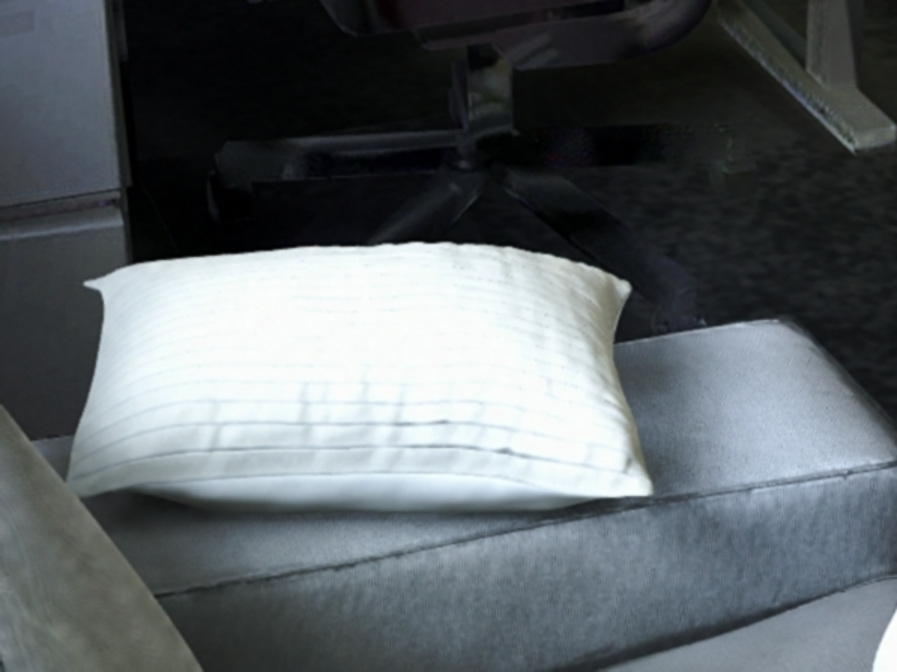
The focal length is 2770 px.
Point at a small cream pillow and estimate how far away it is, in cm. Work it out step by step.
Location: (555, 423)
Edge pixels: (93, 378), (618, 378)
Size in the image = 618 - 93 = 525 px
Real size ≈ 37.8 cm
Distance from the camera = focal length × real size / size in the image = 2770 × 37.8 / 525 = 199.4 cm
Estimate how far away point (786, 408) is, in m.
2.142
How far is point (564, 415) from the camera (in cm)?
195.8
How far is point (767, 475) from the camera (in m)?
2.063
